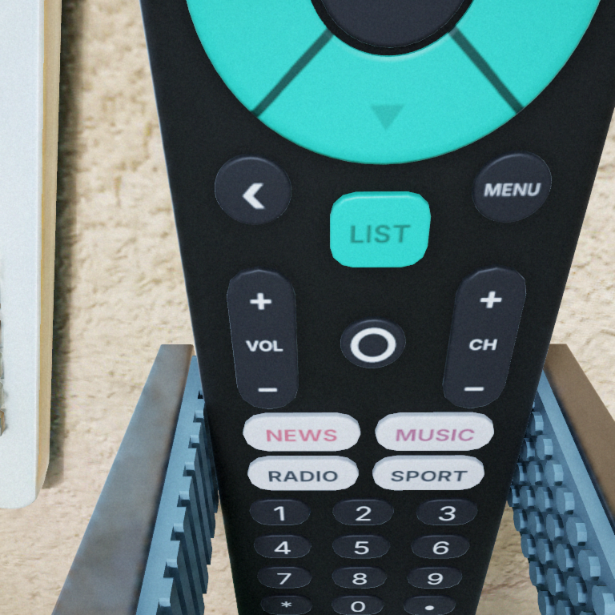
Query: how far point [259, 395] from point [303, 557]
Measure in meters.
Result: 0.038 meters
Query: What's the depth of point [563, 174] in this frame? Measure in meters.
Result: 0.064 meters
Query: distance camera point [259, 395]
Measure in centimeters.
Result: 8.2 centimeters
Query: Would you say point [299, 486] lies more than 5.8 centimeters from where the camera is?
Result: Yes
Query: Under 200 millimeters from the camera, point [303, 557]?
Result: Yes
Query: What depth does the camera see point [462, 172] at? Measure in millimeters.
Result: 64 millimeters
